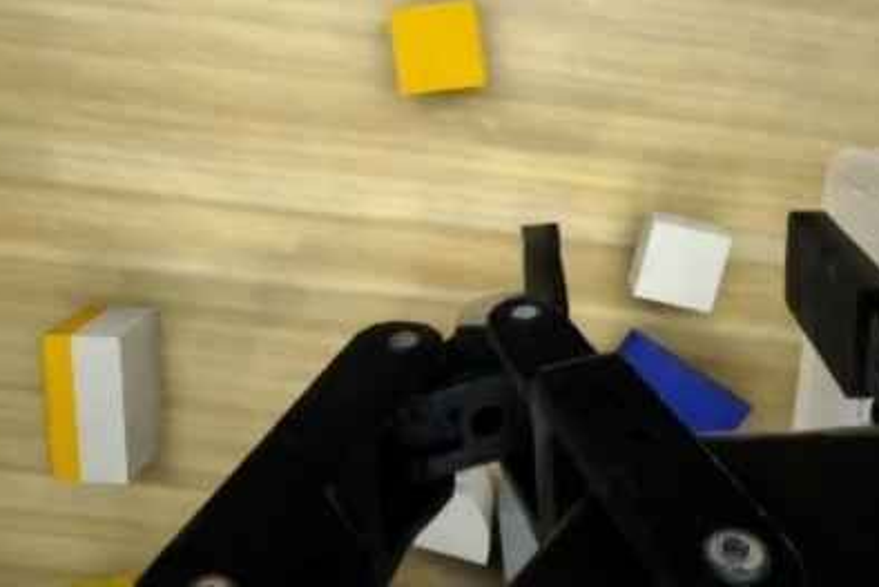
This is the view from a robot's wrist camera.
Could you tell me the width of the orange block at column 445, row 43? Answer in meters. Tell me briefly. It's about 0.033 m across.
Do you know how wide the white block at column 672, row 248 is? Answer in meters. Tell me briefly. Roughly 0.036 m.
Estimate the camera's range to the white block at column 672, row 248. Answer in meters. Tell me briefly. About 0.317 m.
